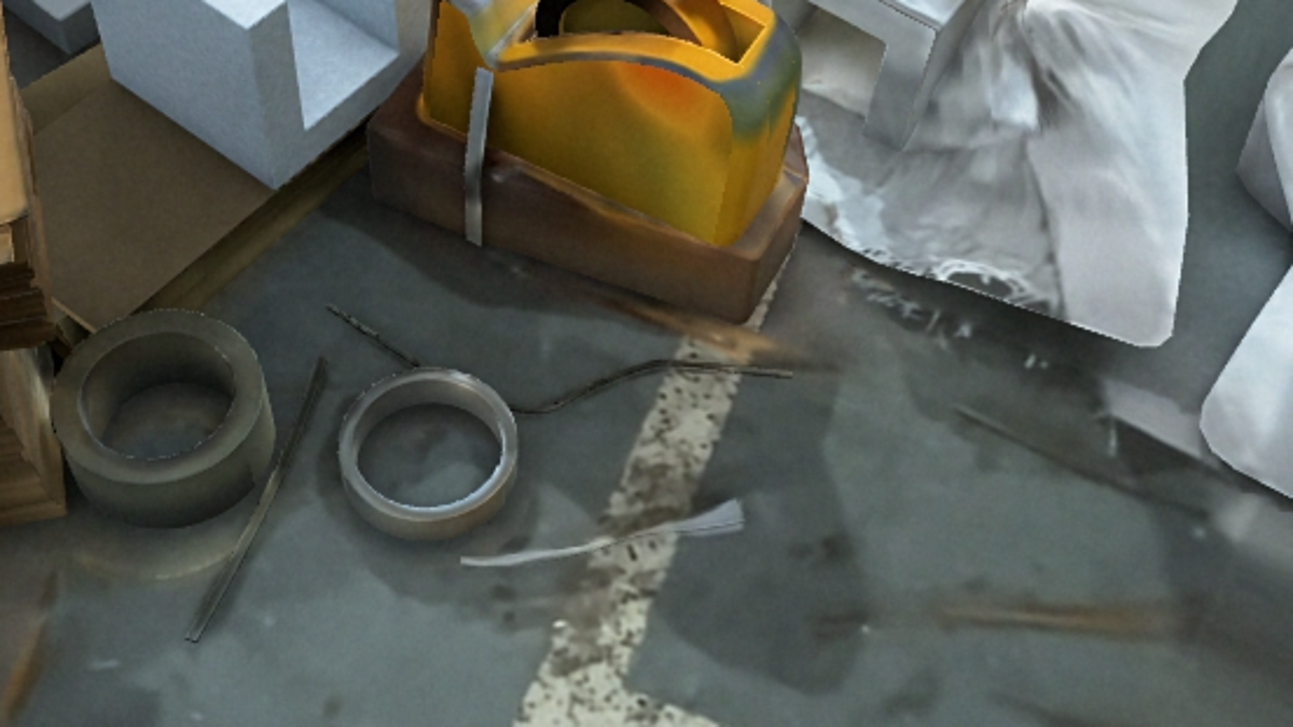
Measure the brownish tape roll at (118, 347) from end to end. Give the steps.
Real size ~ 11.2 cm
Endpoints: (121, 317), (210, 518)
Apparent size = sqrt((210 - 121)**2 + (518 - 317)**2) = 220 px
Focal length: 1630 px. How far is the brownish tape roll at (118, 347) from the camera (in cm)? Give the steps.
Depth = focal length * real size / apparent size = 1630 * 11.2 / 220 = 83.0 cm
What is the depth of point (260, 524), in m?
0.823
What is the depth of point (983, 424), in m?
0.904
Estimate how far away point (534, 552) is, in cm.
83.0
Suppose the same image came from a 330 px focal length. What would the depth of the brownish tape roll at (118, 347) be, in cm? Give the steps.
Depth = focal length * real size / apparent size = 330 * 11.2 / 220 = 16.8 cm
